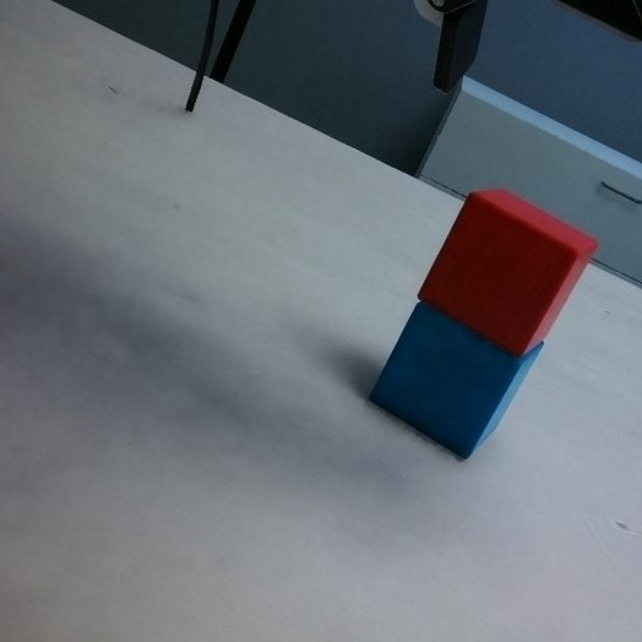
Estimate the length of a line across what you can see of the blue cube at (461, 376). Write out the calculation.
True size ≈ 5.8 cm
Opposite edges: (396, 340), (509, 403)
Size in pixels = √((509 − 396)² + (403 − 340)²) = 129 px
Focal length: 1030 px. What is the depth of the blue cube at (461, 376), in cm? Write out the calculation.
Depth = focal length × true size ÷ size in pixels = 1030 × 5.8 ÷ 129 = 46.3 cm
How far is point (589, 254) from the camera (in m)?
0.429
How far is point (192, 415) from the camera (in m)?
0.361
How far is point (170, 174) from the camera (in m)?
0.614
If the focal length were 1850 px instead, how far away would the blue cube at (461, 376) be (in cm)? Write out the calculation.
Depth = focal length × true size ÷ size in pixels = 1850 × 5.8 ÷ 129 = 83.2 cm
